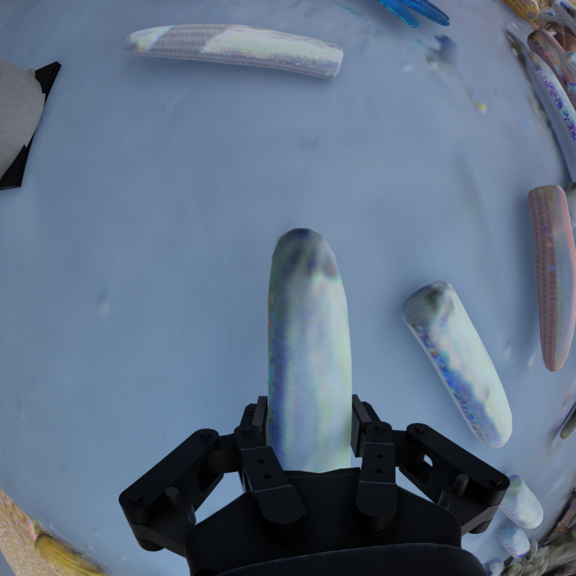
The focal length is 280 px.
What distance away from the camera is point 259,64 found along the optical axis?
0.613 feet

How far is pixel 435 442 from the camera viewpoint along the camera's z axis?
0.321 ft

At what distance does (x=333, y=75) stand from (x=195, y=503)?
290mm

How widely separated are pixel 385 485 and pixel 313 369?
0.062 m

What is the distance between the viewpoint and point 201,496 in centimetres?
9.2

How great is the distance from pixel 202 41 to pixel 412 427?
0.303 m

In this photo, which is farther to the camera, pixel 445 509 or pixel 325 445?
pixel 325 445

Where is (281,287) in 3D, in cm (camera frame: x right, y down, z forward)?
(-0.3, 0.0, 12.9)

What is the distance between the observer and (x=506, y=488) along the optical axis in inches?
2.32

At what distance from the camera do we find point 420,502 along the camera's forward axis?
0.218 ft

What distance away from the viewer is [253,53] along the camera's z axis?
17.4cm

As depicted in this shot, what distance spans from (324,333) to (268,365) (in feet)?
0.114

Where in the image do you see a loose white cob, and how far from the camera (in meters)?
(301, 422), 0.124 meters

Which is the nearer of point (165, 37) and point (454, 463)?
point (454, 463)

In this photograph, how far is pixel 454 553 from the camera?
0.099 feet

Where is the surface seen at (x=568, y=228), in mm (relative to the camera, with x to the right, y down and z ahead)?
(251, -53, 162)

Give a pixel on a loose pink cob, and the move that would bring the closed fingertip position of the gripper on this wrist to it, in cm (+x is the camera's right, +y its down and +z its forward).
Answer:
[561,332], offset (23.3, -3.5, 1.2)

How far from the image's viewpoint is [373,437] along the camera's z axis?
0.108m

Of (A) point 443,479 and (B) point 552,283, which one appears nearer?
(A) point 443,479
